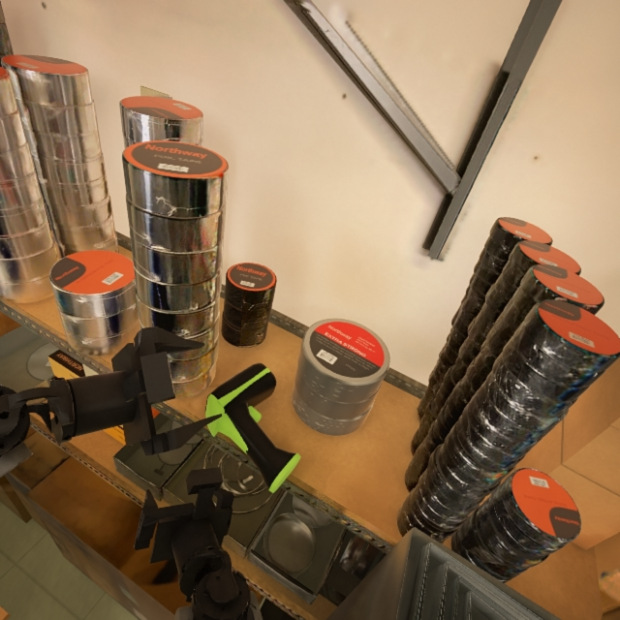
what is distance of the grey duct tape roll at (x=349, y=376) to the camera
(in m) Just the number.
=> 0.572
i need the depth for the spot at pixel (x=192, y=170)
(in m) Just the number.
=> 0.439
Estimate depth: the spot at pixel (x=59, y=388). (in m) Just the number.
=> 0.338
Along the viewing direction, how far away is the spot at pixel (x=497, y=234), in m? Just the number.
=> 0.467
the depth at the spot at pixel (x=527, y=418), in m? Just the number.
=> 0.337
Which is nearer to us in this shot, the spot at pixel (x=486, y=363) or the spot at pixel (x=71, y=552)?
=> spot at pixel (x=486, y=363)
